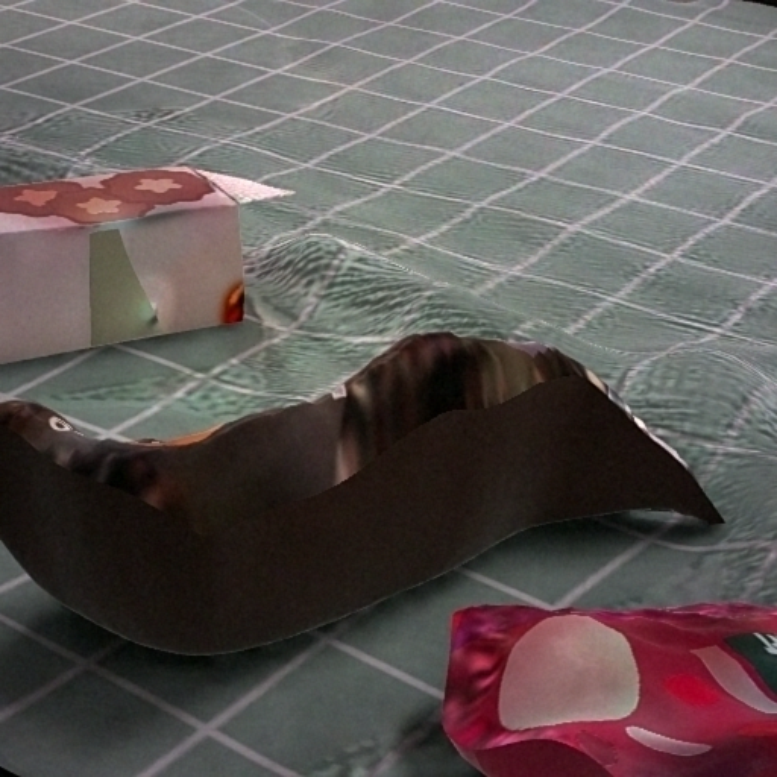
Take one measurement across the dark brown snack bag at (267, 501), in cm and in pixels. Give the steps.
Physical size: about 17.1 cm
Edges: (4, 545), (658, 438)
Apparent size = sqrt((658 - 4)^2 + (545 - 438)^2) = 663 px
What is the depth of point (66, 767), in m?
0.45
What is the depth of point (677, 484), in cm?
55.1
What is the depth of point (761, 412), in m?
0.60
